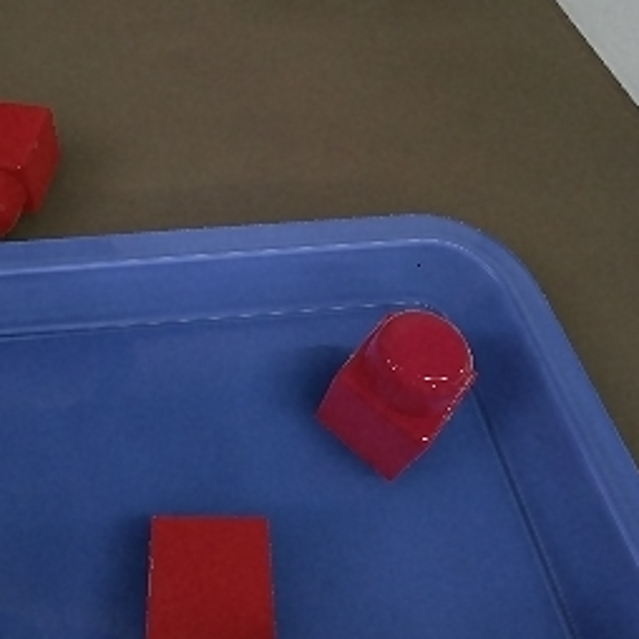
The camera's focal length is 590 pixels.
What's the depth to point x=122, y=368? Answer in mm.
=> 218 mm
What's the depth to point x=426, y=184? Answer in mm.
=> 296 mm
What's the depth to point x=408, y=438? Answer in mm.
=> 191 mm
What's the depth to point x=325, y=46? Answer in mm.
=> 338 mm
